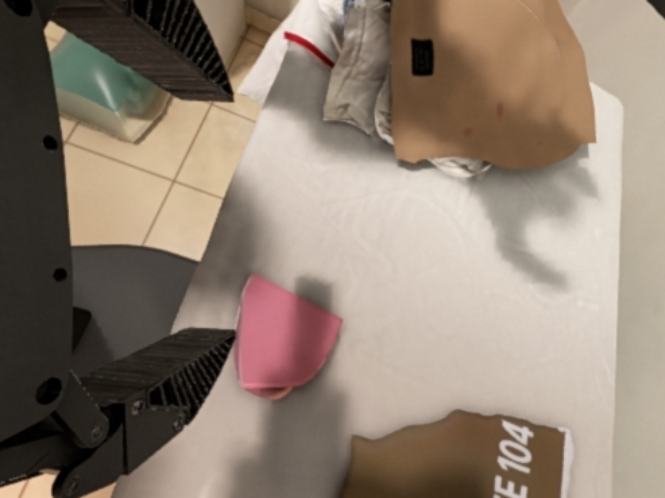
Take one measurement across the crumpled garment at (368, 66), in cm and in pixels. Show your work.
Actual size ~ 5.3 cm
Edge pixels: (337, 63), (388, 68)
Size in the image = sqrt((388 - 337)**2 + (68 - 63)**2) = 51 px
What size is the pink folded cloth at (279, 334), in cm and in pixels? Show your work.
Actual size ~ 8.8 cm
Edge pixels: (250, 392), (298, 297)
Size in the image = sqrt((298 - 250)**2 + (392 - 297)**2) = 106 px
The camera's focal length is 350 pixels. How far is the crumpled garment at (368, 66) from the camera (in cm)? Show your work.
Distance = focal length * actual size / size in the image = 350 * 5.3 / 51 = 36.4 cm
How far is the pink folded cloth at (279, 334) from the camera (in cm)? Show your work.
Distance = focal length * actual size / size in the image = 350 * 8.8 / 106 = 29.1 cm
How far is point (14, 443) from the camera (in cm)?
7.9
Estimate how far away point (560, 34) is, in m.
0.396
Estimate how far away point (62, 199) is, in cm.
6.7
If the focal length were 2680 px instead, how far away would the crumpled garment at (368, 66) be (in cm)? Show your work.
Distance = focal length * actual size / size in the image = 2680 * 5.3 / 51 = 278.5 cm
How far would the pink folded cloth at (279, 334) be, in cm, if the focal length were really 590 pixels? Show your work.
Distance = focal length * actual size / size in the image = 590 * 8.8 / 106 = 49.0 cm
